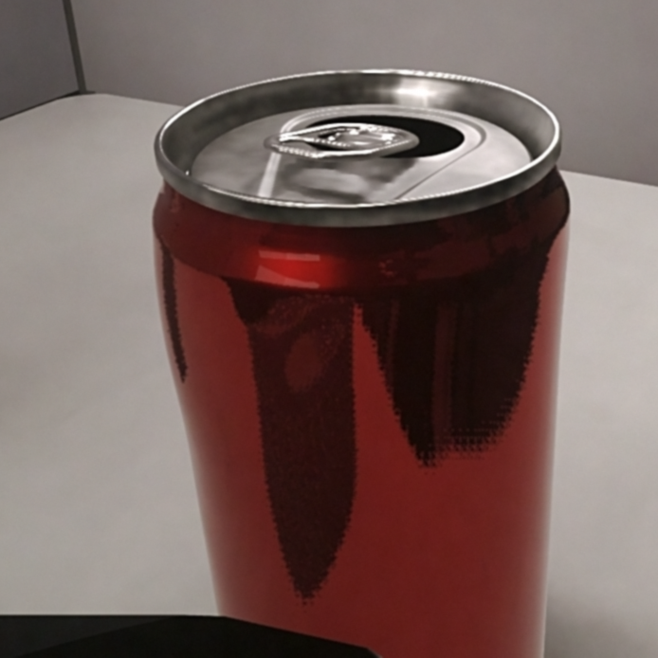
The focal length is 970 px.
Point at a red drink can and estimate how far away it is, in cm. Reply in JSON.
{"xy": [396, 258], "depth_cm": 11.1}
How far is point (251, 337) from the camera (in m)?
0.116
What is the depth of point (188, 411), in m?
0.134
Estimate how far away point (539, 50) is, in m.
0.498
